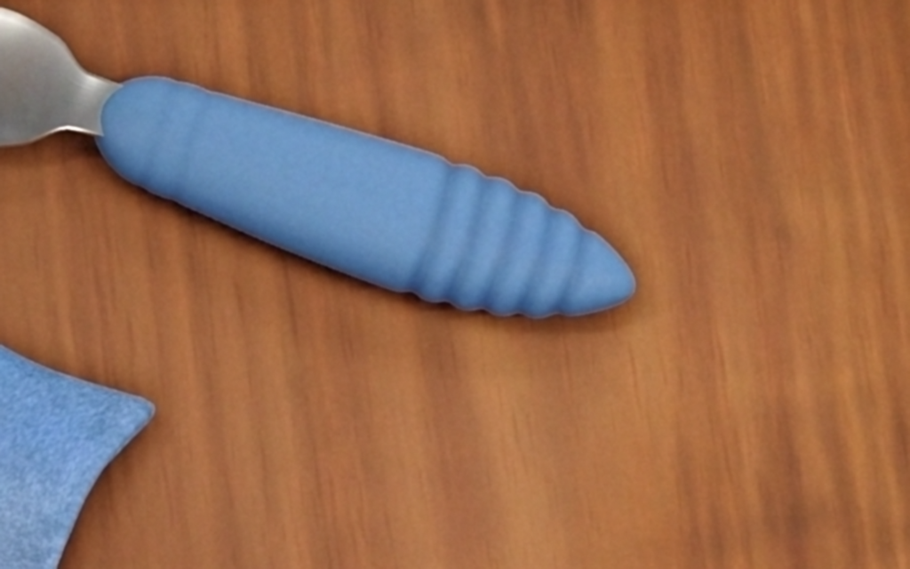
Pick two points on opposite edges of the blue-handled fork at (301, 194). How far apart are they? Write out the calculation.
True size ≈ 2.2 cm
Opposite edges: (283, 248), (326, 122)
Apparent size = √((326 − 283)² + (248 − 122)²) = 133 px
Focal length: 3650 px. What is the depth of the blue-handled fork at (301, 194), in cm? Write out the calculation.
Depth = focal length × true size ÷ apparent size = 3650 × 2.2 ÷ 133 = 60.4 cm
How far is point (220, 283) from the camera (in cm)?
59.6
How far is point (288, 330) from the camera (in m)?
0.595
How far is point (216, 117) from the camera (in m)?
0.589
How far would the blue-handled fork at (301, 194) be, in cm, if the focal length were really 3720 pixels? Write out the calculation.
Depth = focal length × true size ÷ apparent size = 3720 × 2.2 ÷ 133 = 61.5 cm
